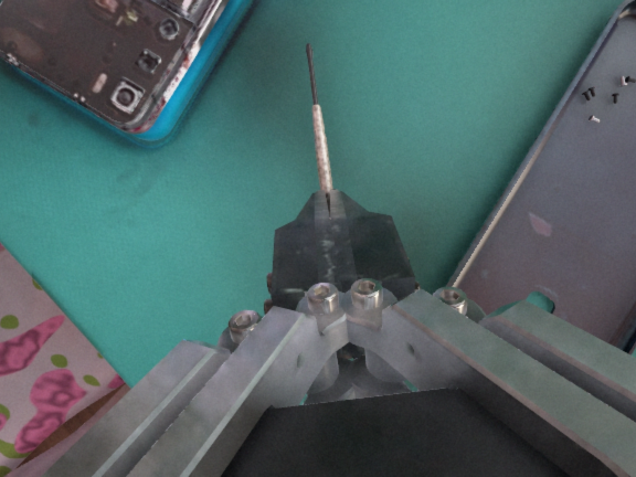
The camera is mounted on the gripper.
Is the small screwdriver seen at (324, 156) less than 56 millimetres from the camera?
A: No
B: Yes
=> A
Is the blue phone cover seen at (188, 82) less than 100 millimetres from the camera?
A: No
B: Yes
=> A
Is the spot at (50, 54) less than 240 millimetres from the camera?
A: Yes
B: No
=> A
Is the spot at (595, 219) less than 300 millimetres from the camera?
A: No
B: Yes
=> B
